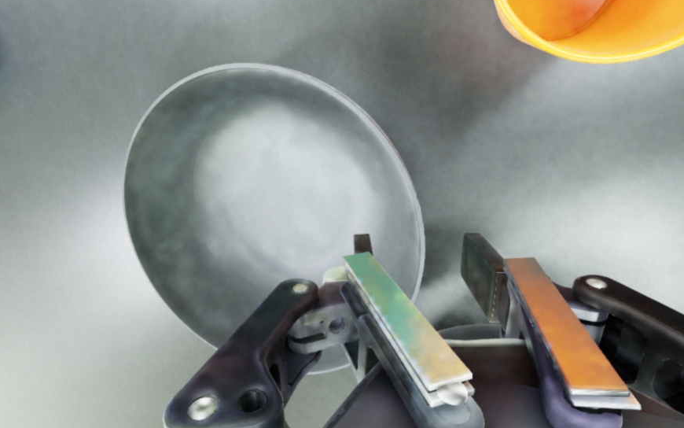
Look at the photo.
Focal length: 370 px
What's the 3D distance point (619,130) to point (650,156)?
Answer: 2.1 cm.
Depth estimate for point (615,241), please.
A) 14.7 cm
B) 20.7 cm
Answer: B)
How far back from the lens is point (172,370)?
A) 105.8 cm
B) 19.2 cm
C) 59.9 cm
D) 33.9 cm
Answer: D)
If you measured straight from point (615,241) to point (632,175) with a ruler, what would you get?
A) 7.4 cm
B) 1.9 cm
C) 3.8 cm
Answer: C)
